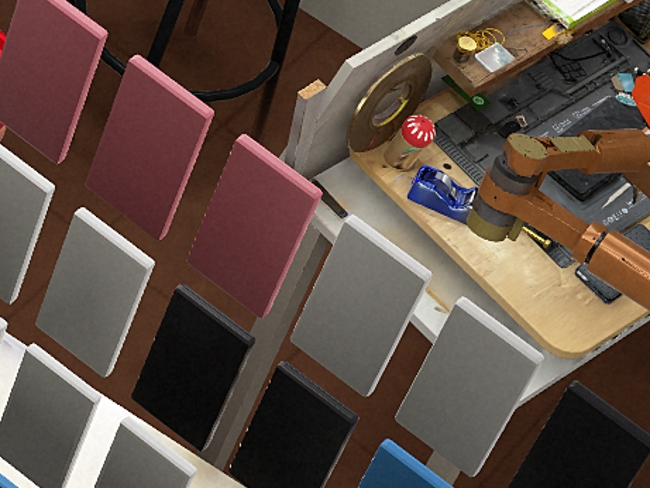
| proximity winner the surface at (x=574, y=229) vs the grey silicone mat seen at (x=530, y=93) | the surface at (x=574, y=229) |
| depth reading for the blue tape dispenser seen at (x=453, y=199) | 4.55 m |
| viewer distance to the small plastic box seen at (x=494, y=62) | 4.56 m |
| lens-to-surface at (x=305, y=75) distance | 5.74 m |
